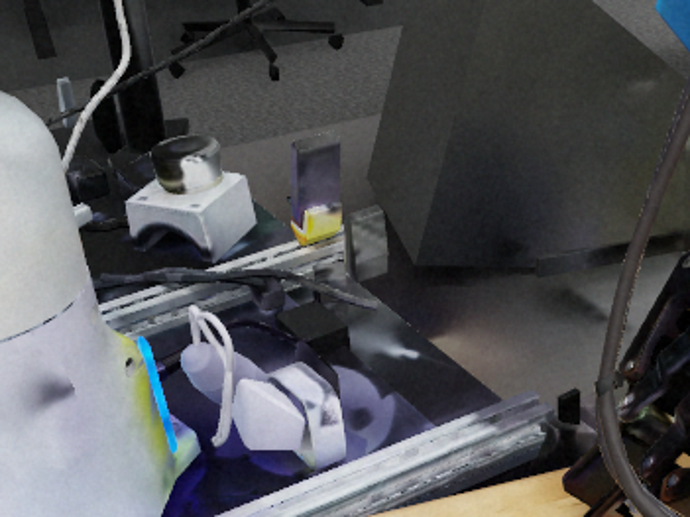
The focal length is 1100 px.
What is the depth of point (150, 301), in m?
0.80
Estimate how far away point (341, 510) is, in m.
0.62
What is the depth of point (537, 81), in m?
2.28
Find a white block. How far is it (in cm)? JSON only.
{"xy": [203, 199], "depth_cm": 89.3}
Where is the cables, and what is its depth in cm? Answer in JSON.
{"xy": [203, 280], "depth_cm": 79.3}
